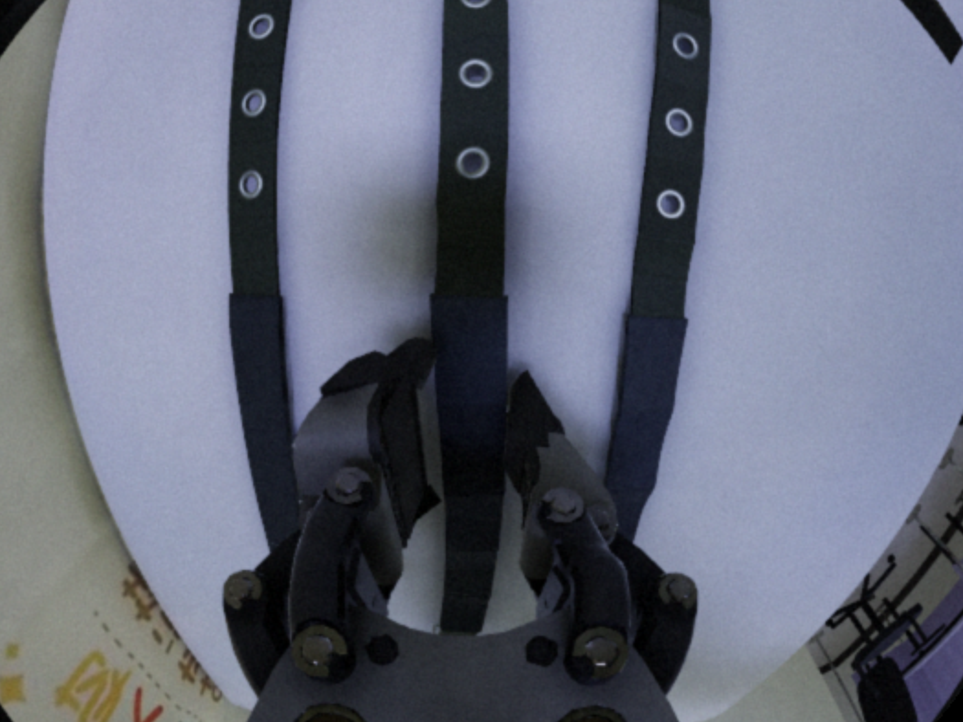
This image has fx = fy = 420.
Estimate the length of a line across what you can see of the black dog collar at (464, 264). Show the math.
Physical span ≈ 1.9 cm
Opposite edges: (436, 264), (504, 264)
Apparent span = 504 − 436 = 68 px
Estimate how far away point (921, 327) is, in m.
0.13
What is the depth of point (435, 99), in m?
0.11
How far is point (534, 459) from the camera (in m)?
0.10
